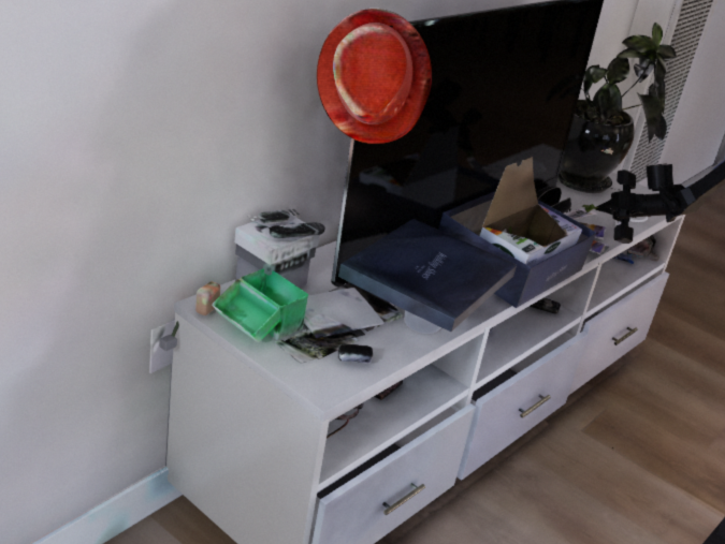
> Depth reading at the red hat seen at column 388, row 61? No need to be exact. Spell it out.
One hundred seventy-three centimetres
> Depth estimate for the potted plant seen at column 604, row 125, please. No need to be exact. Spell it out.
Two hundred sixty-seven centimetres
> Find which of pixel column 723, row 524 and the green bin seen at column 278, row 300 lies farther from the camera.
Pixel column 723, row 524
> How far back from the lens is pixel column 532, row 155? No need to be exact. Spell it out.
Two hundred forty-eight centimetres
